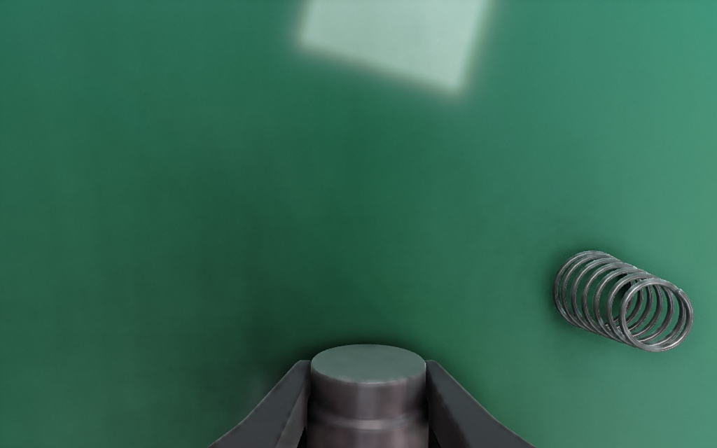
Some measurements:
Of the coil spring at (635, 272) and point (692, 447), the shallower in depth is the coil spring at (635, 272).
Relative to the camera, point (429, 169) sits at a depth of 12.0 centimetres.
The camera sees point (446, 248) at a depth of 12.1 centimetres.
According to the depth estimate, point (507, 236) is 12.1 centimetres from the camera.
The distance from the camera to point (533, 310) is 12.2 centimetres.
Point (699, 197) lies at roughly 12.1 centimetres from the camera.
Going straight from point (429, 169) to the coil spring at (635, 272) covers 4.9 centimetres.
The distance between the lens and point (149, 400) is 12.3 centimetres.
